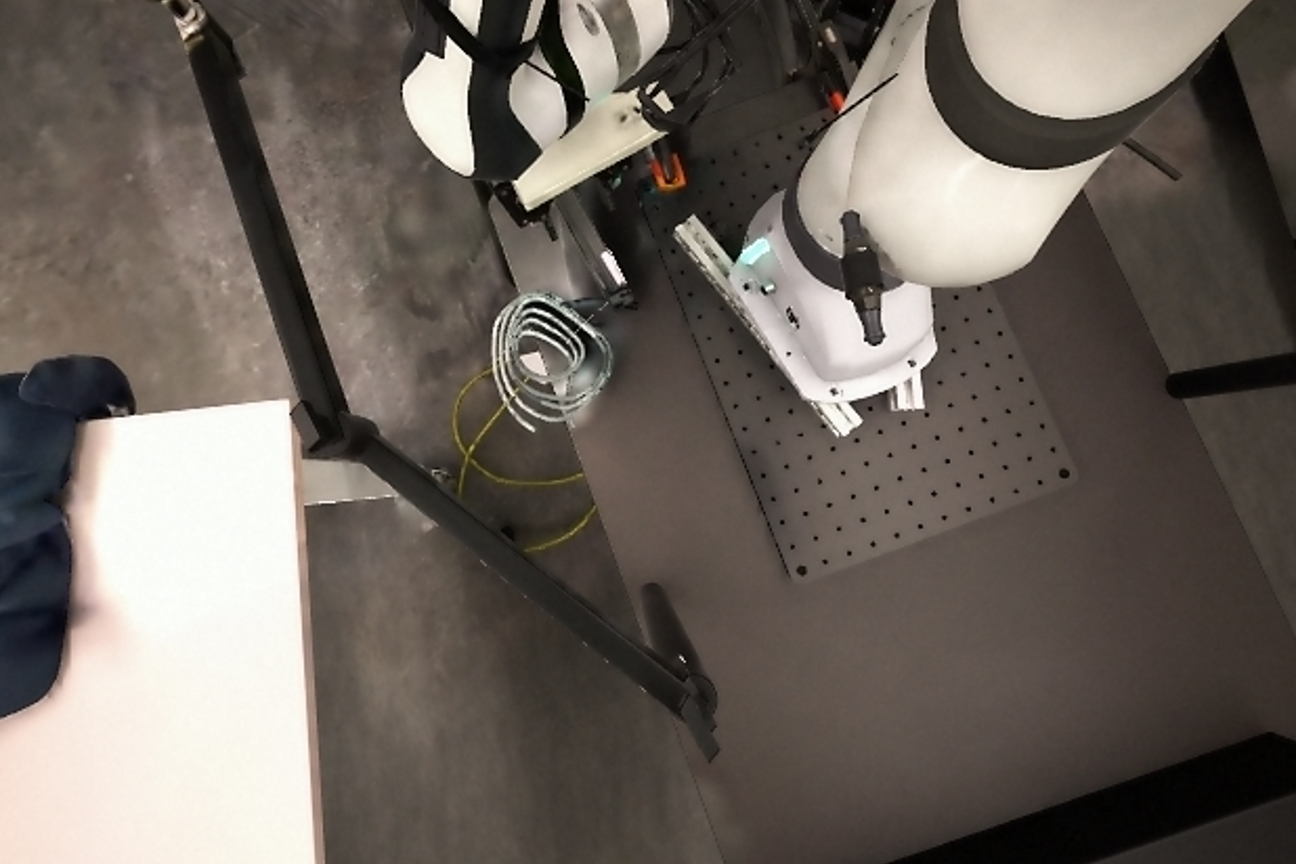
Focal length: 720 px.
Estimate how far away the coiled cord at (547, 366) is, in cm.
80.7
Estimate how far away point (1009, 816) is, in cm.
69.7
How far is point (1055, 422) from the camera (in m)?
0.736
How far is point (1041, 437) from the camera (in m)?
0.723
